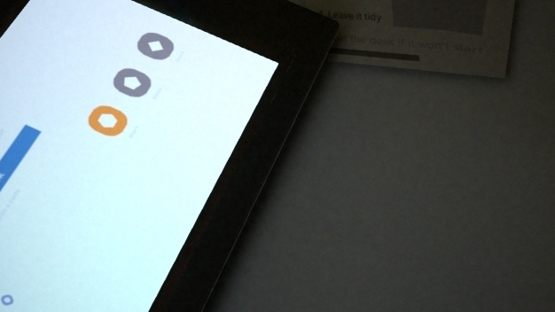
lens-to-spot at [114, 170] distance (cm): 40.3
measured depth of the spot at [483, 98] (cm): 41.5
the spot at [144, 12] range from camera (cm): 45.3
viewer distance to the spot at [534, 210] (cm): 36.2
